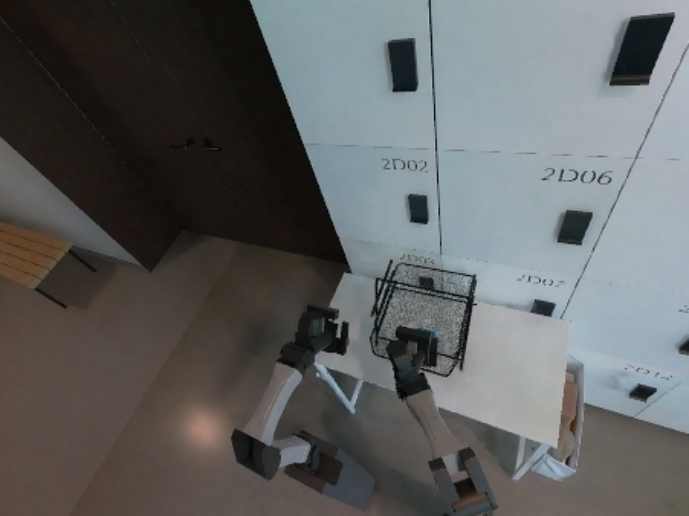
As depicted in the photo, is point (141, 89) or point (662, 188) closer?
point (662, 188)

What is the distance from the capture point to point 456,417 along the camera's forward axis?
190.9 cm

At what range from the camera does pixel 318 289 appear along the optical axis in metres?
2.516

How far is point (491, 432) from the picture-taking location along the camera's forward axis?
184.4 cm

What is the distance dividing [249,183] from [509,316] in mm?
1555

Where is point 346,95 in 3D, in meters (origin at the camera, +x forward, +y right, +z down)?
(0.920, -0.002, -0.391)

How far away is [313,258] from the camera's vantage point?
267.8 centimetres

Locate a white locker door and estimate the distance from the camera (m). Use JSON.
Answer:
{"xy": [481, 211], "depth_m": 1.079}

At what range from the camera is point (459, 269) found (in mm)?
1339

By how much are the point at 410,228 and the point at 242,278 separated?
5.808 feet

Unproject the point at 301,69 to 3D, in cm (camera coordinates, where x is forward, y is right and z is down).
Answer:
(90.1, -10.8, -45.1)

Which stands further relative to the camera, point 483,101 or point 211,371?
point 211,371

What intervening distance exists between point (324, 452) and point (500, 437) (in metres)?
0.999

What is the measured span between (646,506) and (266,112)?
2.215 m

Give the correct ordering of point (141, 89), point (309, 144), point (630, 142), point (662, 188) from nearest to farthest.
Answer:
point (630, 142) < point (662, 188) < point (309, 144) < point (141, 89)

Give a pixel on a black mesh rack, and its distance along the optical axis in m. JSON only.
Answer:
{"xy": [471, 299], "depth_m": 1.148}

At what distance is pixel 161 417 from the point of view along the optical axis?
2.205m

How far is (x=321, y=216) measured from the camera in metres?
2.221

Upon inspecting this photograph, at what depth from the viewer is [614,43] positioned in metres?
0.669
